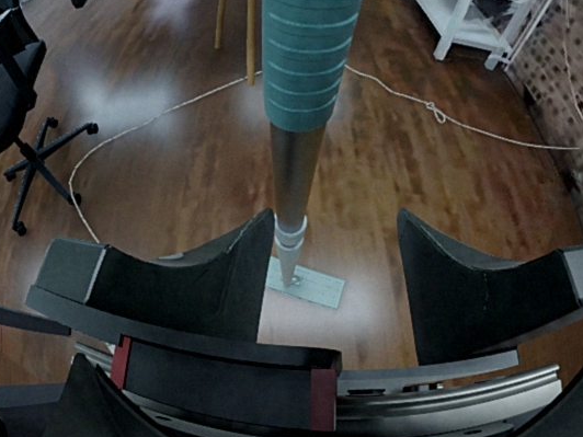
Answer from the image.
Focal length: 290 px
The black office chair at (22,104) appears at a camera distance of 70.1 cm.
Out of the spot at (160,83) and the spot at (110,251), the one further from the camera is the spot at (160,83).
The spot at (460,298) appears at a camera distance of 6.9 cm.
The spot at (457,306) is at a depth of 7.2 cm.
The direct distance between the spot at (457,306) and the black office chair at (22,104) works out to 128.4 cm.
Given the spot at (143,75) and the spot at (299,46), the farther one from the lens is the spot at (143,75).
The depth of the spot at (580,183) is 104.5 cm.
